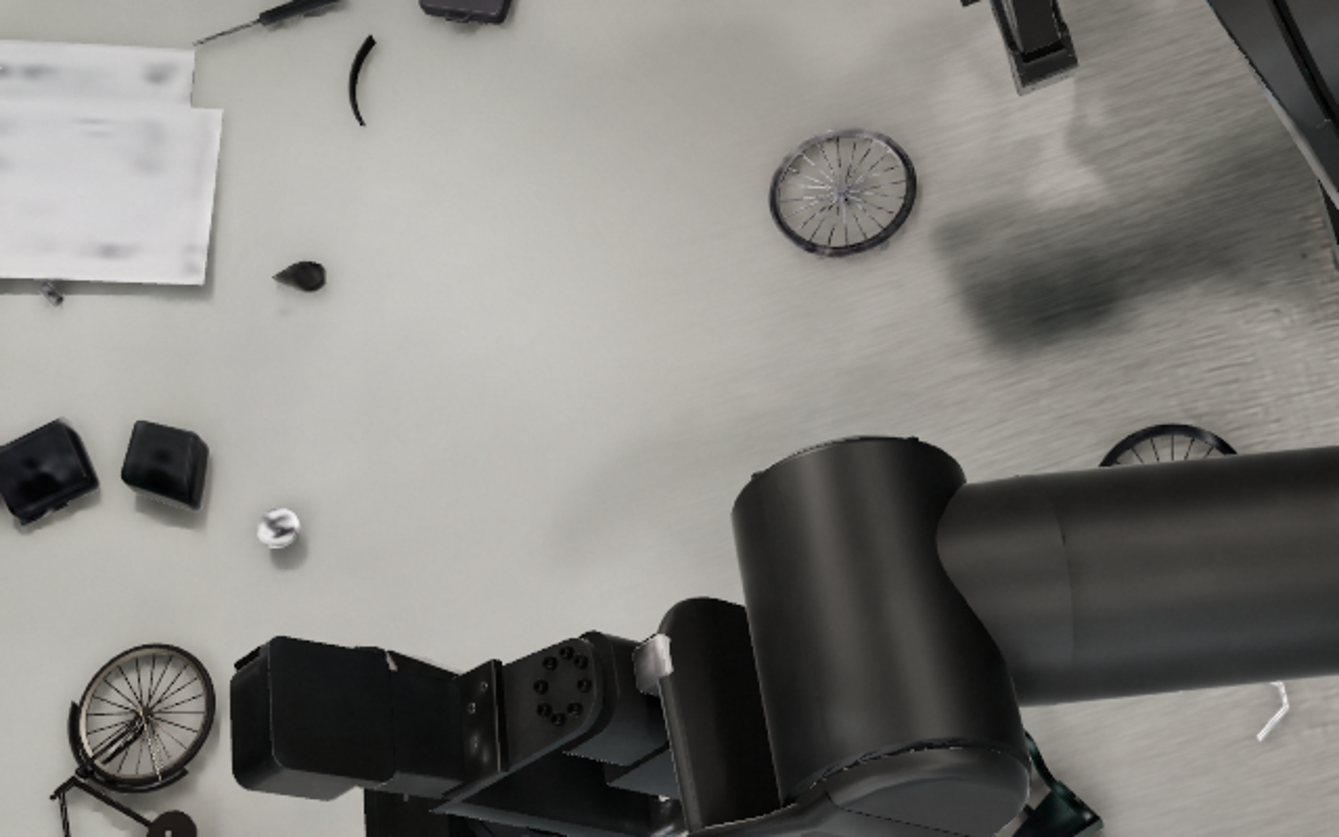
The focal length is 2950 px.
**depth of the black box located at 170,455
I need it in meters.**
roughly 1.35 m

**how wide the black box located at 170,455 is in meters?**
roughly 0.04 m

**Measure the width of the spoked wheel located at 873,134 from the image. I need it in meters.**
roughly 0.07 m

